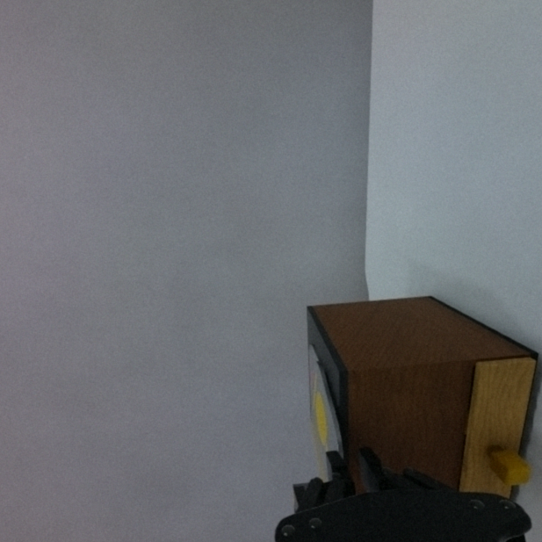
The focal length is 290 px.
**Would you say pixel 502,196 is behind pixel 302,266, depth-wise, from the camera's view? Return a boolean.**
False

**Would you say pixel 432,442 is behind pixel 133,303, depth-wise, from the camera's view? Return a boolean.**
False

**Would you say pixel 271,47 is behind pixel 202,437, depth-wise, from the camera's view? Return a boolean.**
False

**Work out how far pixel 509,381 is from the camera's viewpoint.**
I'd say 18.5 centimeters.

